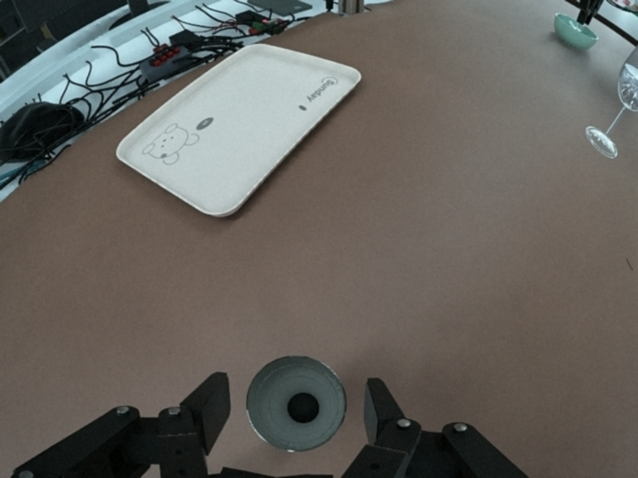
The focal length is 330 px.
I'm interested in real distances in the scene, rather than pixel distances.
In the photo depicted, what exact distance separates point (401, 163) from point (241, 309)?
23.7 cm

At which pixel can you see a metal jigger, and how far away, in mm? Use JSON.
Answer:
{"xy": [301, 388], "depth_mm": 183}

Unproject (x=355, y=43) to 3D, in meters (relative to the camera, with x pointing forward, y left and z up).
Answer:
(0.515, -0.066, 0.347)

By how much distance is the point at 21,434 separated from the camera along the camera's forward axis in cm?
20.4

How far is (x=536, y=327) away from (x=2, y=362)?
23.01 inches

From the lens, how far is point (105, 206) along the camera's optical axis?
1.130 feet

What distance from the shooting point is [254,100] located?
0.423 metres

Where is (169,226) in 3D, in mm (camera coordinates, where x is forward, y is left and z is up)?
(328, 159, 14)

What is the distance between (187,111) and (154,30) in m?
0.435

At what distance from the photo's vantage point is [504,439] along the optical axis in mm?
217

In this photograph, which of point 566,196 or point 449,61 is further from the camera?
point 449,61

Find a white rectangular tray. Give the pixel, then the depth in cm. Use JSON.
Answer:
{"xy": [246, 106], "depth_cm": 41.7}

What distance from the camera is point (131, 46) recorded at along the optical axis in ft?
1.907

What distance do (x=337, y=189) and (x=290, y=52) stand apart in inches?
11.06

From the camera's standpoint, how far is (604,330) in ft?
0.840

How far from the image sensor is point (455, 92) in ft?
1.451

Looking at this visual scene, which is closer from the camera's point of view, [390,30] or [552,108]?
[552,108]

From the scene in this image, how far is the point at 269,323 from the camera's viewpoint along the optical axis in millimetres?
277

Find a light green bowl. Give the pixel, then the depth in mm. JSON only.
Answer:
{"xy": [580, 40], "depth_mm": 551}

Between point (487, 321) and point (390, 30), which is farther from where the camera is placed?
point (390, 30)

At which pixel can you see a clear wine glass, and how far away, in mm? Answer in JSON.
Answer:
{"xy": [604, 143], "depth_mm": 391}
